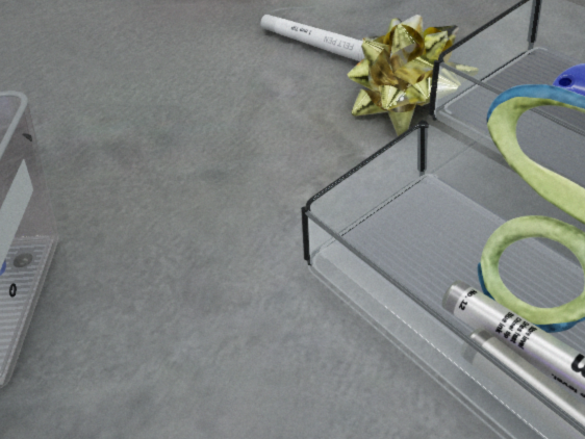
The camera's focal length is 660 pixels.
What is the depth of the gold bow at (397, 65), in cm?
34.2
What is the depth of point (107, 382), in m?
0.249
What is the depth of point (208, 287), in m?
0.278
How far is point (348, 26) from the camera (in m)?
0.433
